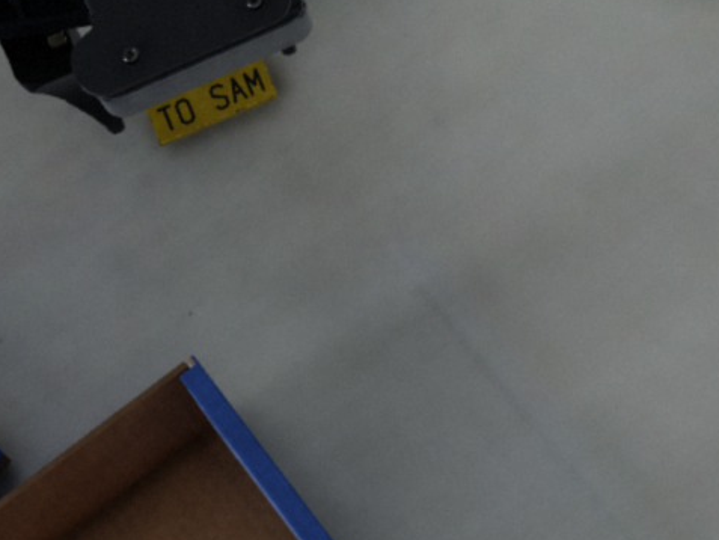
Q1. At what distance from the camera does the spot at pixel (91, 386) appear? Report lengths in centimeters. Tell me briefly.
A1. Somewhere near 115.2cm.

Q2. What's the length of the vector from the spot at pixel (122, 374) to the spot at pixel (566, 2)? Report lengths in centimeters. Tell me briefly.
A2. roughly 22.7cm

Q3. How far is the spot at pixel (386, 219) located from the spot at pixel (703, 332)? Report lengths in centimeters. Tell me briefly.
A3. About 13.0cm apart.

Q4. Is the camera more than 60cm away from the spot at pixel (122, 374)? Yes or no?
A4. yes

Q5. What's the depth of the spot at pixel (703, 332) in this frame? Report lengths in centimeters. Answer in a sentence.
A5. Its depth is about 113.0cm.

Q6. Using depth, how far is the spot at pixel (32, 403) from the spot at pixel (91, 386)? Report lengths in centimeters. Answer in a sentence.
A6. I'd say 2.4cm.

